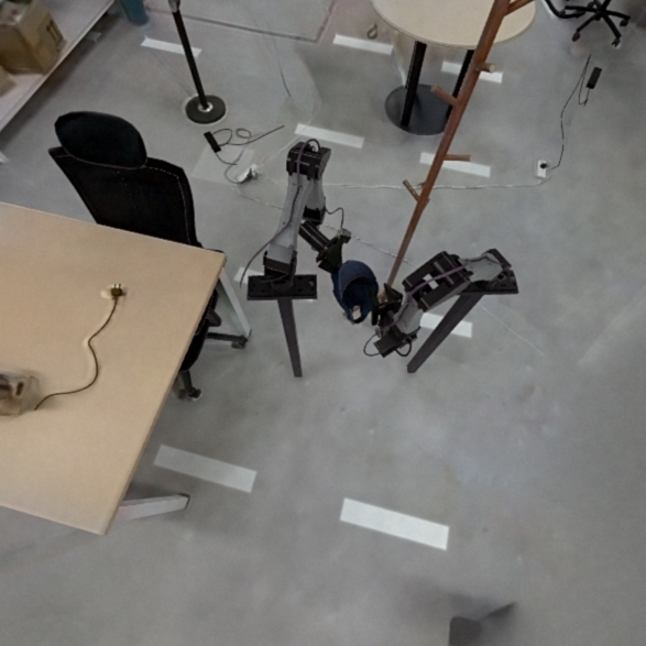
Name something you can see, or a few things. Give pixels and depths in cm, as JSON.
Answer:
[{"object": "office chair", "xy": [95, 139], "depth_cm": 115.8}, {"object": "navy blue cap", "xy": [352, 282], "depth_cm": 125.7}, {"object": "brown wooden coat rack", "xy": [496, 13], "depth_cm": 76.2}]

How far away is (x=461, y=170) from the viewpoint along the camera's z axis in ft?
8.565

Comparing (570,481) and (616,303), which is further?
(616,303)

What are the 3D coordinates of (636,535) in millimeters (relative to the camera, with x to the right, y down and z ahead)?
(1489, 1008, 1702)

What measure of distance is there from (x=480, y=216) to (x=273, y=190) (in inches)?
55.69

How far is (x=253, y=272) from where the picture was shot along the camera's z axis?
7.392 feet

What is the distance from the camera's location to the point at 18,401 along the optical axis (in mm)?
1167

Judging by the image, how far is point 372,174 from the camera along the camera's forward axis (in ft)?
8.473

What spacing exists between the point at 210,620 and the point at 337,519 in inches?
25.99

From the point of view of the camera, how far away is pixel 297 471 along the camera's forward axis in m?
1.805

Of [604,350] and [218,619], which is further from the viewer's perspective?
[604,350]

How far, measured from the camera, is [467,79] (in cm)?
89.7

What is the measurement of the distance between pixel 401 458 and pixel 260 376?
0.846 metres

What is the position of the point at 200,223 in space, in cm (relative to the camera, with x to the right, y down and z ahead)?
(-79.3, -64.5, 239.3)

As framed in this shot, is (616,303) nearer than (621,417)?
No

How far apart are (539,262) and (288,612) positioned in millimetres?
2356

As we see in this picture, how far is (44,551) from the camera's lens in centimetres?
166.6

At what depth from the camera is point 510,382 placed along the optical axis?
6.536ft
